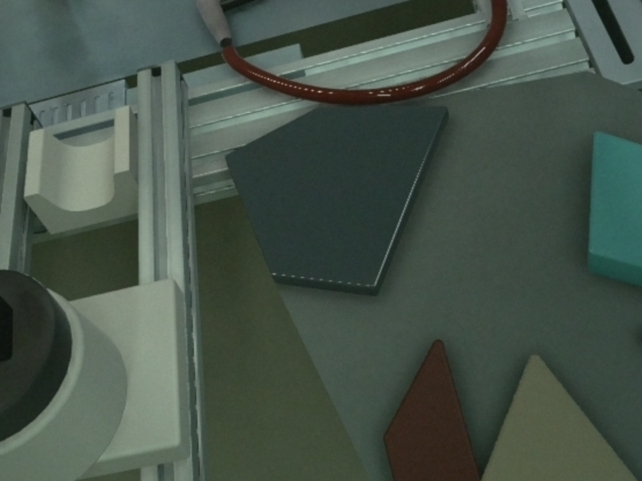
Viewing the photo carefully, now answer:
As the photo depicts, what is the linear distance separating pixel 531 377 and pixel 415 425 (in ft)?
0.21

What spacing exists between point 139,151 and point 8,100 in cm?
17.6

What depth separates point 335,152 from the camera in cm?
61.4

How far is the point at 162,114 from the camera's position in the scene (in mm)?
655

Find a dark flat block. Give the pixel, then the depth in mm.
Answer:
[359, 205], 585 mm

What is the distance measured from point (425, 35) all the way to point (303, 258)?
0.21 m

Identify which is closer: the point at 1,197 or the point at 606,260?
the point at 606,260

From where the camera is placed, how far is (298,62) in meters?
0.69

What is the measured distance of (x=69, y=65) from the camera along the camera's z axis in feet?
2.44

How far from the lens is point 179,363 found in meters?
0.51

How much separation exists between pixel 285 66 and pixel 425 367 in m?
0.28

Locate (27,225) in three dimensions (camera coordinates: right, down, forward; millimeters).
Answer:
(-205, -10, 638)

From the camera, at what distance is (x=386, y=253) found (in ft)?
1.84

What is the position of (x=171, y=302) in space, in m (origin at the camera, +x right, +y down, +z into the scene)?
(-0.084, 0.035, 0.525)

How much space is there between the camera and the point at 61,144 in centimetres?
65.6

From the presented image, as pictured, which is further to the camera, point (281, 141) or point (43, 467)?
point (281, 141)

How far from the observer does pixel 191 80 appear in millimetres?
702

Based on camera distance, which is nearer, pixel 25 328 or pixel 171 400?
pixel 25 328
